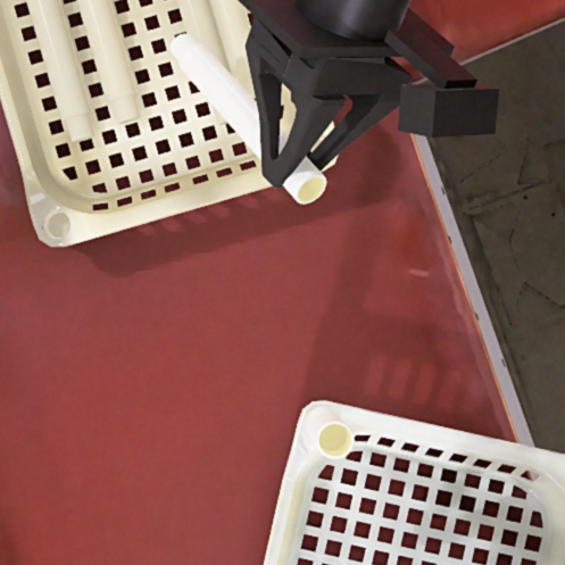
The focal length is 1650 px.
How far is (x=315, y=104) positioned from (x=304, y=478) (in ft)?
0.935

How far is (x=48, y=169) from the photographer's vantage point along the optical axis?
1022 millimetres

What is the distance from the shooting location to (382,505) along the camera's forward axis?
1.028 meters

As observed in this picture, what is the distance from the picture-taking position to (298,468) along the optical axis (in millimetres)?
1004

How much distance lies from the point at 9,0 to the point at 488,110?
36.1 cm

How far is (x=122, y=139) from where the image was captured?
1026 millimetres

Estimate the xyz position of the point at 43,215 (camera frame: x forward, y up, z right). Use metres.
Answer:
(0.986, 0.040, -0.143)

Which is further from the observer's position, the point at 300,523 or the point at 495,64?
the point at 495,64

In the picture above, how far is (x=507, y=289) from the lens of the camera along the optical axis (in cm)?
154.6

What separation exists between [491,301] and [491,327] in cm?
2.6

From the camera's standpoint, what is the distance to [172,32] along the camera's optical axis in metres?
1.028

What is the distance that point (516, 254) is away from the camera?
1546mm

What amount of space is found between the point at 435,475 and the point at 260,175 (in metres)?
0.218

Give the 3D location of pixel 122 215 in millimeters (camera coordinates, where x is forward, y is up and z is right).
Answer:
(986, 40, -96)

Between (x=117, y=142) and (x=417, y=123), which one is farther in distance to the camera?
(x=117, y=142)

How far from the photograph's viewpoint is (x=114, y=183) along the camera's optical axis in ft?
3.365

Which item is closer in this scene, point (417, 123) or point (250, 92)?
point (417, 123)
